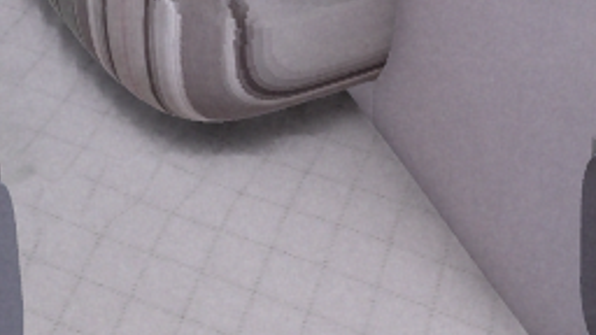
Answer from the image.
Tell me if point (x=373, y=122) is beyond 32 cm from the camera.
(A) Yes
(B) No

(A) Yes

